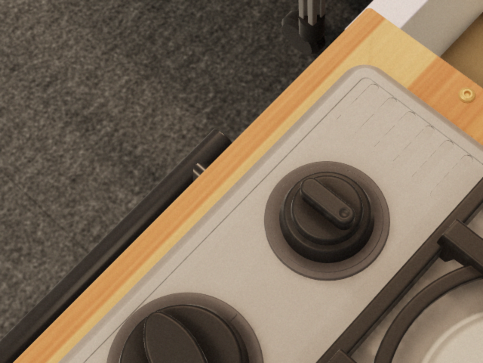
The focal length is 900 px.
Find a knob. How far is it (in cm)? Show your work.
Pixel: (320, 214)
Edge pixels: (294, 185), (359, 251)
Apparent size = √((359 − 294)² + (251 − 185)²) = 93 px
Physical size ≈ 3.5 cm
Distance = focal length × physical size / apparent size = 900 × 3.5 / 93 = 33.9 cm
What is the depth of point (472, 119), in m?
0.373
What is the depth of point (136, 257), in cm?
36.1
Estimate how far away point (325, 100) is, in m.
0.367
